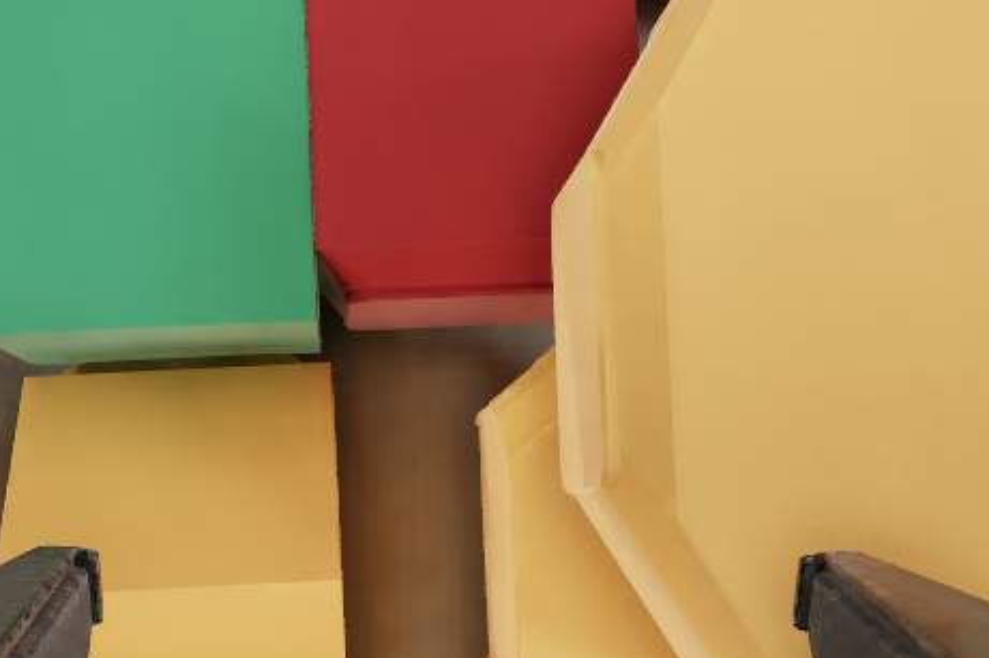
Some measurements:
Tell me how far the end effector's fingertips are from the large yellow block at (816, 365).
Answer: 3.6 cm
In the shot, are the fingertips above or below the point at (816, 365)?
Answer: below
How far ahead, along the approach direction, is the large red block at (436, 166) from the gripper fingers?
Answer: 6.0 cm
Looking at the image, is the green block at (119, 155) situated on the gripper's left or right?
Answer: left
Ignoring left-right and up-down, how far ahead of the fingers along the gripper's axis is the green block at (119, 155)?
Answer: 6.0 cm
